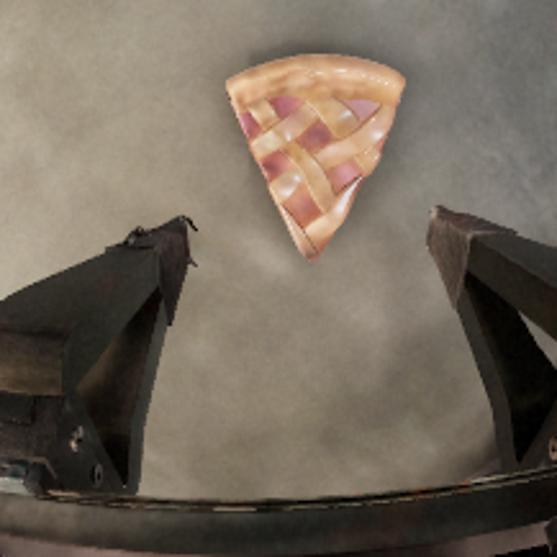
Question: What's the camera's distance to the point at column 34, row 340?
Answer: From where the picture was taken, the point at column 34, row 340 is about 8.1 cm away.

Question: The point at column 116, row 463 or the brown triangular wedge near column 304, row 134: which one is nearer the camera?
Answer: Weighing the point at column 116, row 463 against the brown triangular wedge near column 304, row 134 for camera distance, the nearer is the point at column 116, row 463.

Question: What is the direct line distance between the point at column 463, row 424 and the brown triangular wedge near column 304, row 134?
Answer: The straight-line distance between the point at column 463, row 424 and the brown triangular wedge near column 304, row 134 is 17.1 cm.

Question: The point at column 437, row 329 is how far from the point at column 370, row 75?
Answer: Taking depth into account, the point at column 370, row 75 and the point at column 437, row 329 are 11.7 cm apart.

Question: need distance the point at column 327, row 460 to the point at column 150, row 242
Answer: The point at column 327, row 460 and the point at column 150, row 242 sit about 17.9 cm from each other.

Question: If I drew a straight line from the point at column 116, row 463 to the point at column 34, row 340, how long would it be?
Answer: The point at column 34, row 340 lies at a distance from the point at column 116, row 463 of about 4.3 cm.

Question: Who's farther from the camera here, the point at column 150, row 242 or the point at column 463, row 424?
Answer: Between the point at column 150, row 242 and the point at column 463, row 424, the object deeper in the scene is the point at column 463, row 424.

